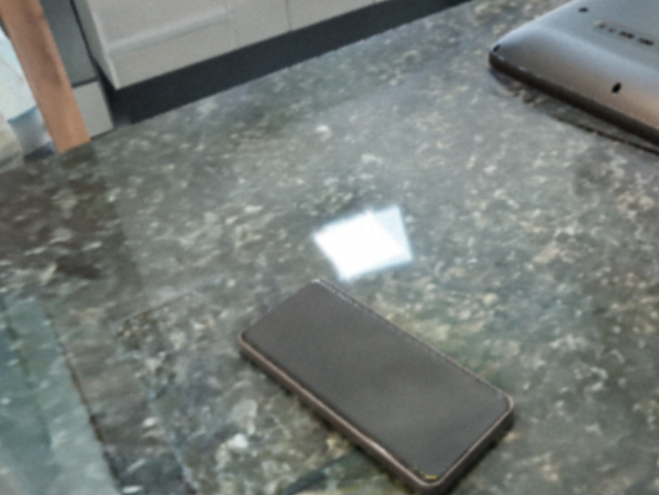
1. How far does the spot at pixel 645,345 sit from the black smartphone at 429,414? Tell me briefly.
Straight line: 149 millimetres.
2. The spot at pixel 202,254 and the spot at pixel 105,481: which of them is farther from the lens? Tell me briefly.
The spot at pixel 202,254 is the farther one.
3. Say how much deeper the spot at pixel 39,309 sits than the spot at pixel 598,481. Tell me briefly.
Just about 141 millimetres.
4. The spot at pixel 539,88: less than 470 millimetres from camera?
no
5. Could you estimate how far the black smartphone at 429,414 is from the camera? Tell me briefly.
416 millimetres, roughly.
